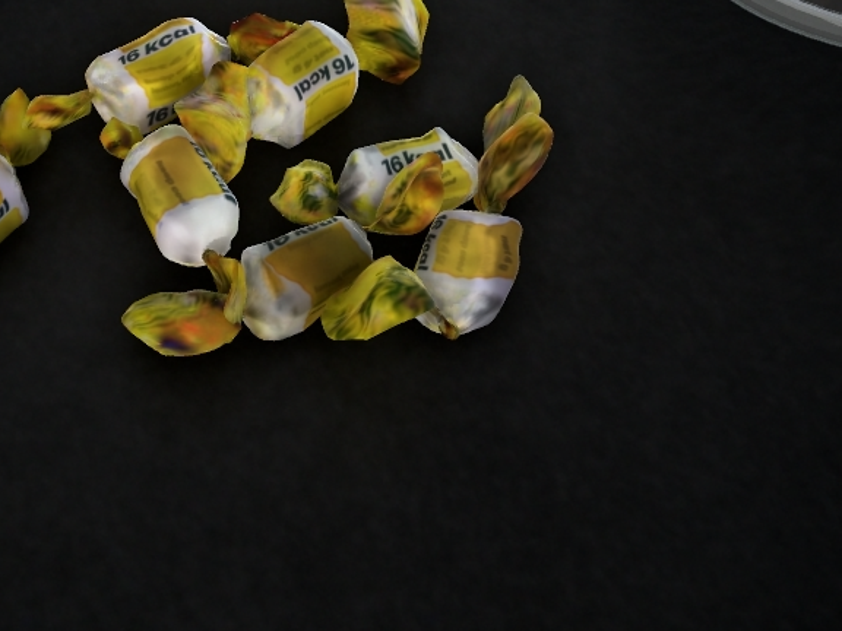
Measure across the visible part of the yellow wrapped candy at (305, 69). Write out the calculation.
Physical span ≈ 1.7 cm
Opposite edges: (287, 36), (333, 118)
Apparent span = √((333 - 287)² + (118 - 36)²) = 94 px
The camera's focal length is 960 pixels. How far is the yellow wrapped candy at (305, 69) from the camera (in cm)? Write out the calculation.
Depth = focal length · physical span / apparent span = 960 · 1.7 / 94 = 17.4 cm
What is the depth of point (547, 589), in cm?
14.6
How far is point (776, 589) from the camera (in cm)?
14.7
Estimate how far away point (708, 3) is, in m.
0.20
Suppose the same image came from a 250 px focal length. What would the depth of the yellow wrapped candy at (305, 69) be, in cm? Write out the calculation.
Depth = focal length · physical span / apparent span = 250 · 1.7 / 94 = 4.5 cm
